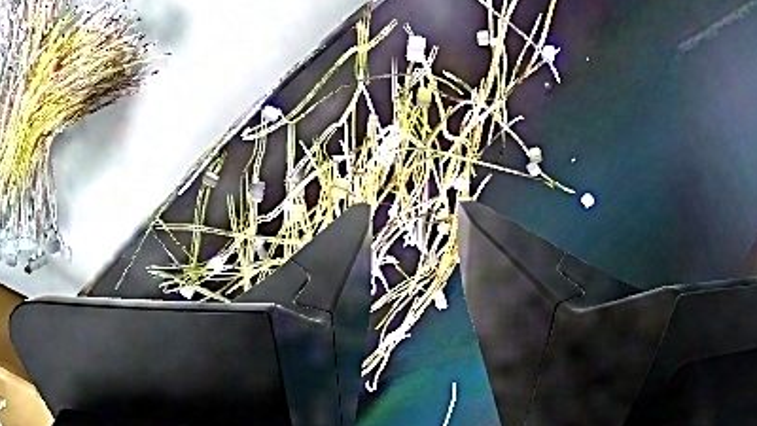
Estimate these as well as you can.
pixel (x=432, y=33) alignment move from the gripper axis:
Right by 12 millimetres, then up by 33 millimetres
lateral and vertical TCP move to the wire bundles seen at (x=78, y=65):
Left by 115 millimetres, then up by 32 millimetres
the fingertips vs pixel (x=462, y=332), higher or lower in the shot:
Higher
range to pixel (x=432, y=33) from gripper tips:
88 millimetres
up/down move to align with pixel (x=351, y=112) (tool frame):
Up by 4 millimetres
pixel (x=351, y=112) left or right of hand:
Left
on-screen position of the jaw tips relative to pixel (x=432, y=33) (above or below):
Below
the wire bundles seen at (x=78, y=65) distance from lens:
151 millimetres
